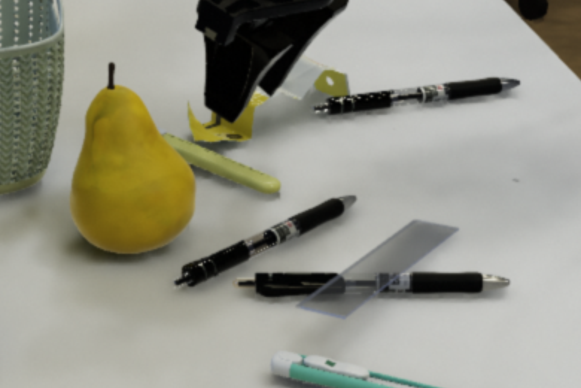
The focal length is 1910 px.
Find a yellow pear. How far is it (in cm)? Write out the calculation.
Position in the image: (119, 181)
Endpoints: (70, 203), (162, 136)
Apparent size = sqrt((162 - 70)^2 + (203 - 136)^2) = 114 px
True size: about 6.3 cm
Depth = focal length * true size / apparent size = 1910 * 6.3 / 114 = 105.6 cm
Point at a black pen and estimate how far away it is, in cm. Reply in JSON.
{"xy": [507, 84], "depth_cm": 127.3}
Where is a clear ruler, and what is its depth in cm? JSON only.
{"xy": [414, 235], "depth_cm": 108.2}
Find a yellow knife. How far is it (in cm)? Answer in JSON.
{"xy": [198, 157], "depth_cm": 115.6}
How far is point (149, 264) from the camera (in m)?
1.054
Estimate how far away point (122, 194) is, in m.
1.028
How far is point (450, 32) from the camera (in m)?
1.376
